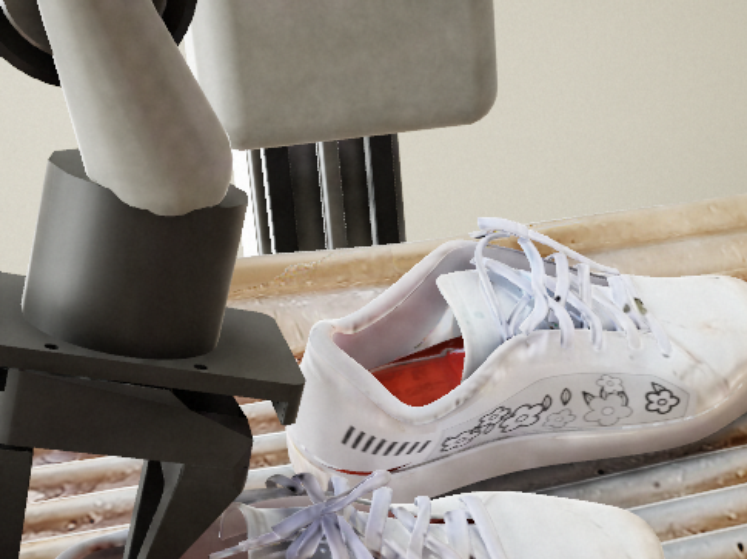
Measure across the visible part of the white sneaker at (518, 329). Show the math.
True size ≈ 10.4 cm
Edges: (494, 217), (547, 464)
Size in pixels = √((547 − 494)² + (464 − 217)²) = 253 px
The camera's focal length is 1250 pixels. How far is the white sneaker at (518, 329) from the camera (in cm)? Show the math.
Distance = focal length × true size ÷ size in pixels = 1250 × 10.4 ÷ 253 = 51.4 cm
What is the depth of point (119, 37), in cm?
30.7
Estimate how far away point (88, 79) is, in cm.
31.2
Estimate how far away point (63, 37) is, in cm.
30.6
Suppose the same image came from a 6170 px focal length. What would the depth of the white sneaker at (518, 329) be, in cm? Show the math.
Distance = focal length × true size ÷ size in pixels = 6170 × 10.4 ÷ 253 = 253.6 cm
